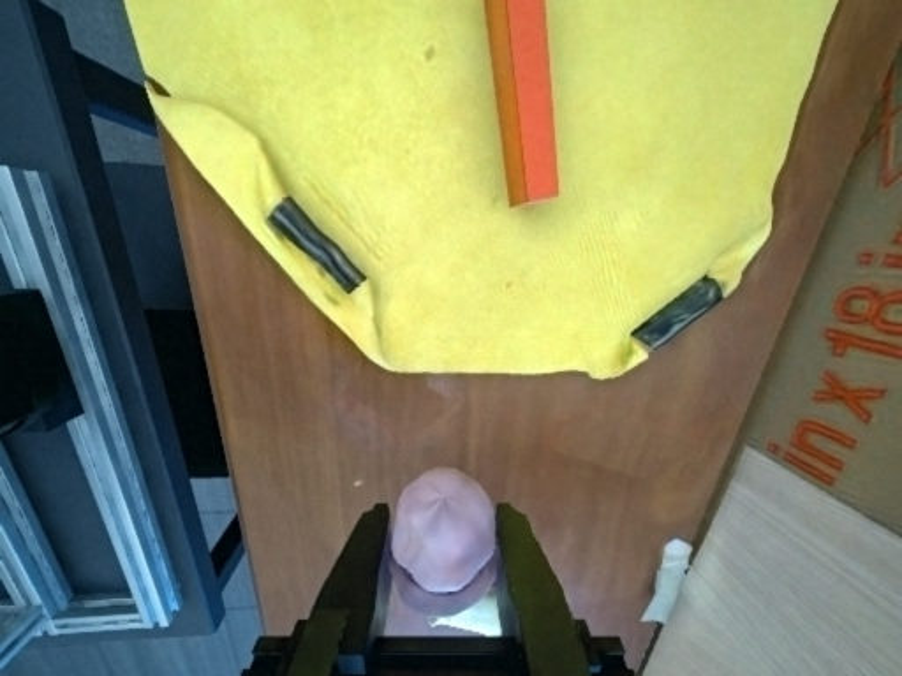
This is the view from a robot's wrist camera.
1. Robot, how far up or down in your own frame do you need to shift to line up with the orange block seen at column 525, row 46? In centimeters, please. Return JSON. Count down as positive.
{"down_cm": -17.1}
2. The orange block seen at column 525, row 46: still ahead of the fingertips after they advance 7 cm in the direction they face? Return JSON.
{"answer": false}
3. Where's the orange block seen at column 525, row 46 relative to the claw, left or right? Return JSON.
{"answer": "right"}
